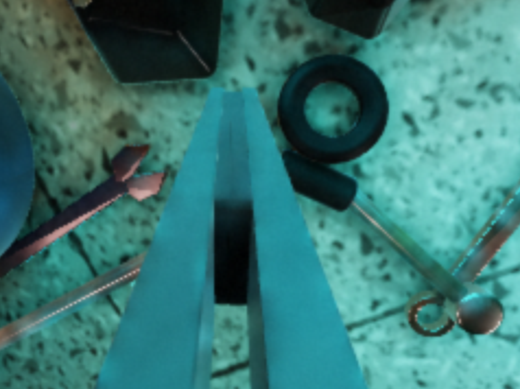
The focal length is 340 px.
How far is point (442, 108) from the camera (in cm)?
19.1
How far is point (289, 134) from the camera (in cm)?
18.5
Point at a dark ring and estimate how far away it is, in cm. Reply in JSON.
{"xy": [306, 143], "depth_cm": 18.3}
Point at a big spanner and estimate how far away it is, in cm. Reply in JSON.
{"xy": [33, 243], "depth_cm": 23.9}
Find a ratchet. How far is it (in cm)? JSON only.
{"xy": [322, 180], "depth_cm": 18.7}
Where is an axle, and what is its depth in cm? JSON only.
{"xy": [108, 283], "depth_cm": 22.6}
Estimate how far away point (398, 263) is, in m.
0.212
